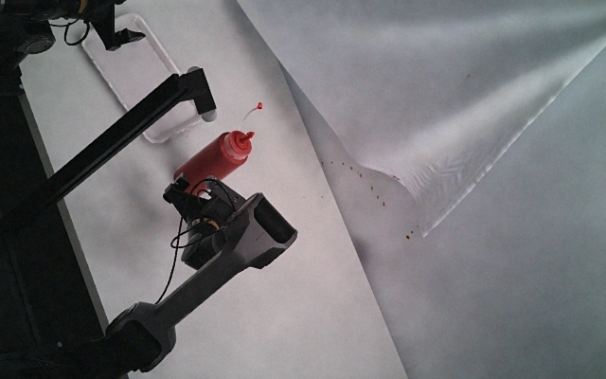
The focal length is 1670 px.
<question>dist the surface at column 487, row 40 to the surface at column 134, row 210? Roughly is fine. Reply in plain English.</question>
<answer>Somewhere around 0.7 m.</answer>
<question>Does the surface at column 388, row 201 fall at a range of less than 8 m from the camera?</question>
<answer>yes</answer>
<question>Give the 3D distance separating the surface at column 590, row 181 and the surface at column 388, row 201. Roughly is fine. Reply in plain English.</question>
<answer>I'd say 0.5 m.</answer>
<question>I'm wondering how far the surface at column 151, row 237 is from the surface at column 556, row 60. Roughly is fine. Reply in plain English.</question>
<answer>About 0.8 m.</answer>
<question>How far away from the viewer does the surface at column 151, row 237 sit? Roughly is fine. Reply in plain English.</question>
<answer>Roughly 3.1 m.</answer>
